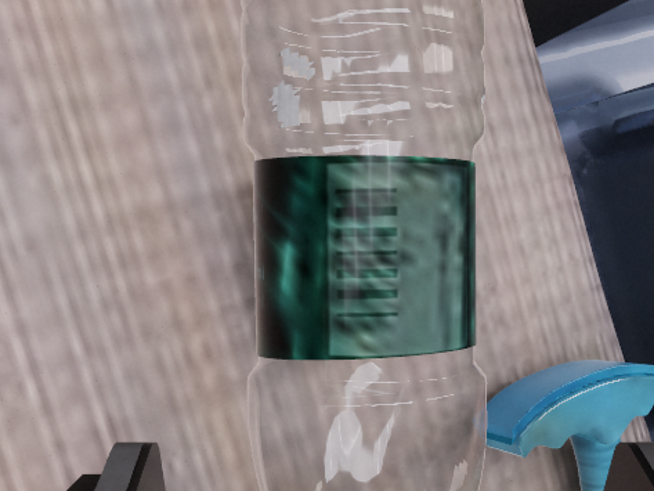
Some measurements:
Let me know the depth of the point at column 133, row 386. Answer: 19.2 centimetres
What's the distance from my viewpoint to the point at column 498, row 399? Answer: 23.0 centimetres
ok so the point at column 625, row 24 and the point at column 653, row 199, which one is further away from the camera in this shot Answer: the point at column 625, row 24
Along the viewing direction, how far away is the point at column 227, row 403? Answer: 20.2 centimetres
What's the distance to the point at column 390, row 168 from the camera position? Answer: 15.2 centimetres
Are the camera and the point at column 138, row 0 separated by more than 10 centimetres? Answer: yes
